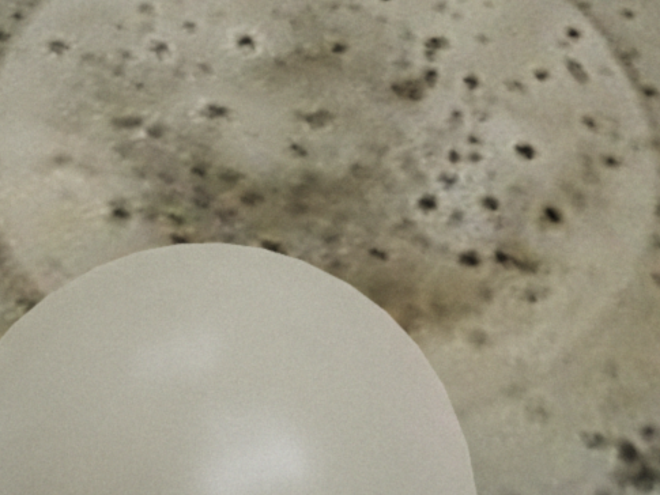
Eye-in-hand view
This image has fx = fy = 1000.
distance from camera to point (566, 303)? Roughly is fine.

13 centimetres

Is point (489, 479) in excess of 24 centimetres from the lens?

Nope

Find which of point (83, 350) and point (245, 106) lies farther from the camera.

Point (245, 106)

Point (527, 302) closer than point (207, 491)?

Nope

